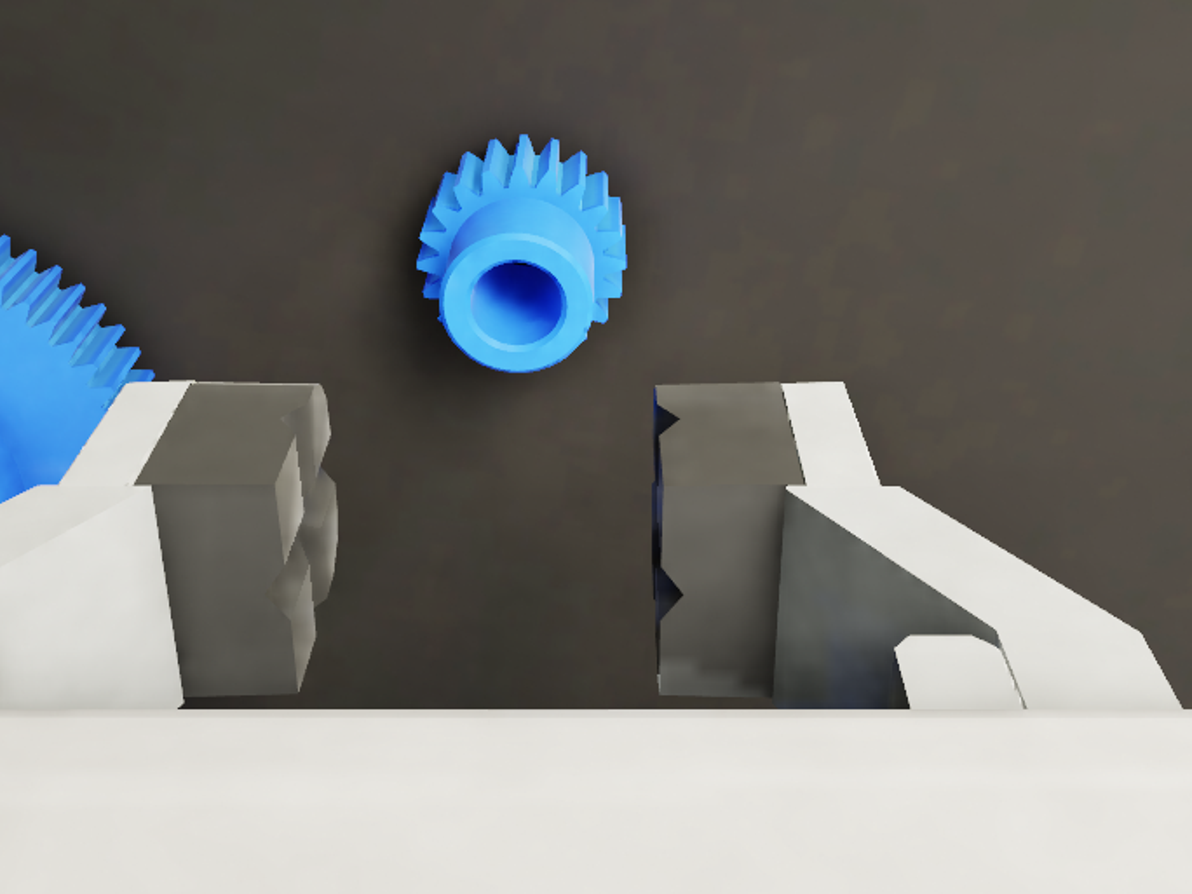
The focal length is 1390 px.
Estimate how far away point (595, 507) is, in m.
0.171
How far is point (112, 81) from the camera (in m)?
0.149
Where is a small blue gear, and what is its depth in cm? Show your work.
Location: (501, 335)
Opposite edges: (420, 239), (623, 268)
Size in pixels = sqrt((623 - 420)^2 + (268 - 239)^2) = 205 px
Physical size: about 2.2 cm
Distance = focal length * physical size / size in pixels = 1390 * 2.2 / 205 = 14.9 cm
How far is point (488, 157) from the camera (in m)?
0.147
